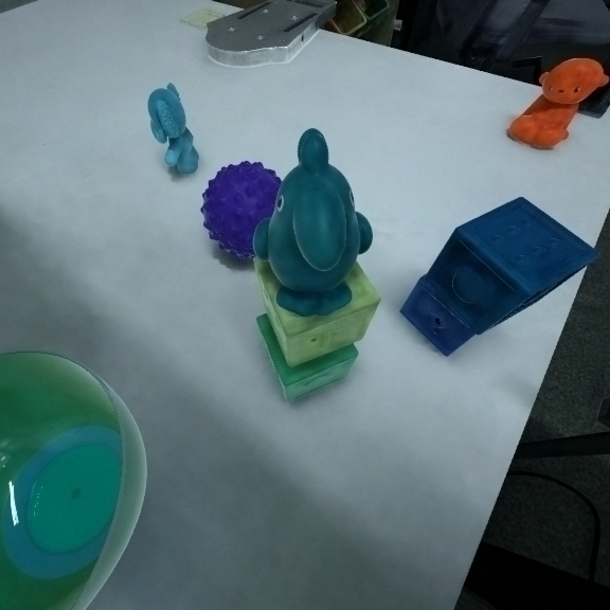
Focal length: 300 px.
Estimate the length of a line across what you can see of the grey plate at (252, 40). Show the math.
Actual size ≈ 23.4 cm
Edge pixels: (205, 39), (324, 25)
Apparent size = sqrt((324 - 205)^2 + (39 - 25)^2) = 120 px
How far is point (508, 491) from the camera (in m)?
0.724
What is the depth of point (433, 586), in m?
0.179
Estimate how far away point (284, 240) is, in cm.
12.2
